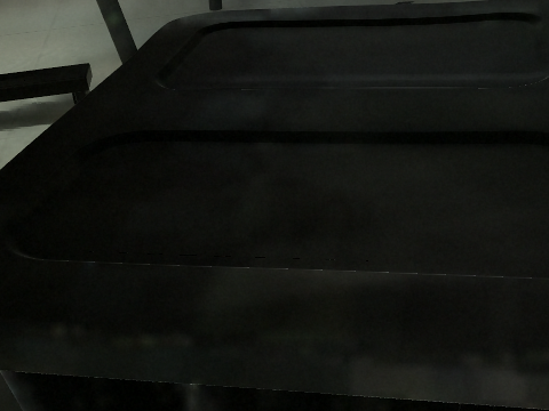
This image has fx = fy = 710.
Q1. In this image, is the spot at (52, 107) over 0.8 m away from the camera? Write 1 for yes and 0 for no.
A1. 1

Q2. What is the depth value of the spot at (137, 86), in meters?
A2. 0.60 m

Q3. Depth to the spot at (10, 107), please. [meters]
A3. 1.32 m

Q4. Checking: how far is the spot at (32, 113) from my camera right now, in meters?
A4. 1.29 m

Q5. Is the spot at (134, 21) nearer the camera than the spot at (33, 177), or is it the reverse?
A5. The spot at (33, 177)

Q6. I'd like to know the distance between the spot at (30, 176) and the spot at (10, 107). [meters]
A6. 0.94 m

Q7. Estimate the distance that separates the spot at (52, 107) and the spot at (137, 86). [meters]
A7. 0.77 m

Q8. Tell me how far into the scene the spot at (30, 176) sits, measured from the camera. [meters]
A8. 0.46 m

